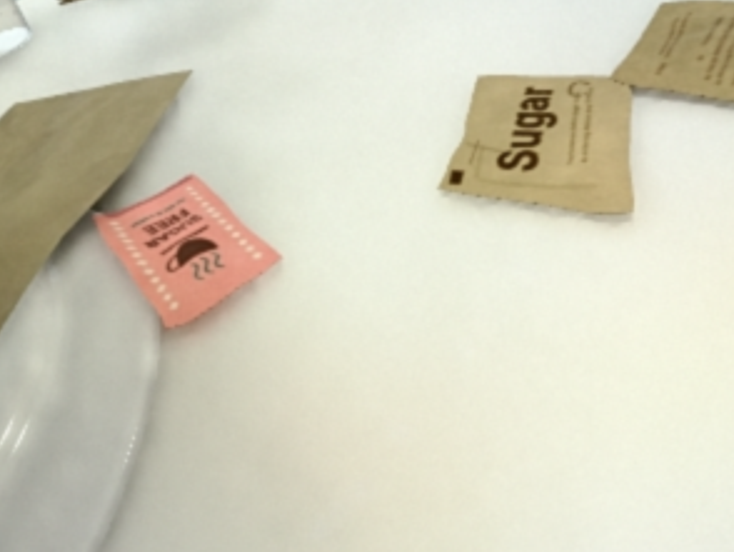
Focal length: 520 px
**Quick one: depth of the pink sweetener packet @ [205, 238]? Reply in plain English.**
From the lens, the pink sweetener packet @ [205, 238] is about 154 millimetres away.

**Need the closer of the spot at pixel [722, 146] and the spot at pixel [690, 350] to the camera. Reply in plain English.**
Checking the spot at pixel [722, 146] against the spot at pixel [690, 350], the one with less depth is the spot at pixel [690, 350].

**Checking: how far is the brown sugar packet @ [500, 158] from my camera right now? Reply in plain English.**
The brown sugar packet @ [500, 158] appears at a camera distance of 151 millimetres.

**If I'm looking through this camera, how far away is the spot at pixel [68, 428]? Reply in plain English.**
Along the camera's viewing axis, the spot at pixel [68, 428] is 121 millimetres out.

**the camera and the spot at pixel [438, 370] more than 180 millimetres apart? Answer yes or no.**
No

